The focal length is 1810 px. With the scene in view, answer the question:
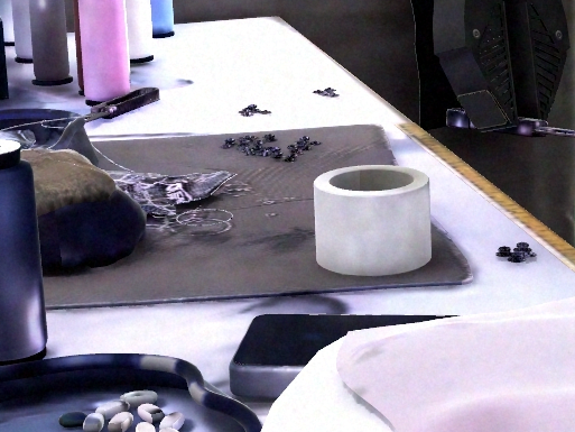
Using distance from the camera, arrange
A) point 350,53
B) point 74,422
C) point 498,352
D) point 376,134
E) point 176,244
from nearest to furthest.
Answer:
1. point 498,352
2. point 74,422
3. point 176,244
4. point 376,134
5. point 350,53

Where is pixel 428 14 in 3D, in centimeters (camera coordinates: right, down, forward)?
(13.9, -19.9, 177.1)

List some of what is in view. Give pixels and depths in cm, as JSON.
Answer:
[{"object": "pink thread spool", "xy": [98, 21], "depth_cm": 139.5}, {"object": "slate-blue thread spool", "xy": [9, 258], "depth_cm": 86.1}]

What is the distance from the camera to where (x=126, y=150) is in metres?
1.269

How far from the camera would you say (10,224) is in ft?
2.814

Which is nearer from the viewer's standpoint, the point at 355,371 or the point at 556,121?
the point at 355,371

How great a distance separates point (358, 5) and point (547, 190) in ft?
0.961

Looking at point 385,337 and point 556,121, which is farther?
point 556,121

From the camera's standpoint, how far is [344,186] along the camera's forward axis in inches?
40.02

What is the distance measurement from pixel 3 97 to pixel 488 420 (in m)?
1.047

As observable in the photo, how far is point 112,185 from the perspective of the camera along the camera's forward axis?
102.5 centimetres

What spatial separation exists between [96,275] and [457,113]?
0.722 ft

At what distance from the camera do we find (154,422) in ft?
2.609

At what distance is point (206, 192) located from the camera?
3.714 feet

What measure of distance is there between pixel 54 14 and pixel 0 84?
0.079m

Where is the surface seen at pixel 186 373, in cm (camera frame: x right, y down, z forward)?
(-4.4, 6.9, 80.4)

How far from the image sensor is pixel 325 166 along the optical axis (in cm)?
120.6

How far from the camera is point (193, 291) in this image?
3.183 ft
